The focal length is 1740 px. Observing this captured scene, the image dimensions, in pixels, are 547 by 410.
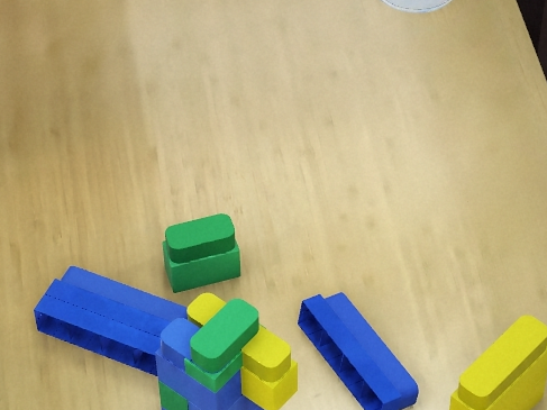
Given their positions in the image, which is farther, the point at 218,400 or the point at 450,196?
the point at 450,196

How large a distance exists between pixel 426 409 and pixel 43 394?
32.6 cm

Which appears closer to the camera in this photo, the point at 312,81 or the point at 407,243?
the point at 407,243

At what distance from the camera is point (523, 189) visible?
1622 millimetres

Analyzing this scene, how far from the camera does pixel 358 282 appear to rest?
155.3 centimetres

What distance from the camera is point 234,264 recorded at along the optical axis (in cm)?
154.2

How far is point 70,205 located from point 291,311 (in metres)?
0.241

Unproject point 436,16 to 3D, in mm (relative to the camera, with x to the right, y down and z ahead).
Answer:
(166, -192, 1774)

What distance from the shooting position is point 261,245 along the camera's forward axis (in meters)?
1.582

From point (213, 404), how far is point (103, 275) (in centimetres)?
25.0

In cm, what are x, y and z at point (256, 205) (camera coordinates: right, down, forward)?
(-1.6, 0.0, 161.4)

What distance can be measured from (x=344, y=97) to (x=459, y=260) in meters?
0.228

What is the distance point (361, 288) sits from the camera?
1.549 meters

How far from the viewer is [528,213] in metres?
1.602

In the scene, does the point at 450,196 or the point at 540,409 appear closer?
the point at 540,409

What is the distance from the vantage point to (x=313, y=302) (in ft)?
4.914

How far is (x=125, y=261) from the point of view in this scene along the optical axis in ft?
5.159
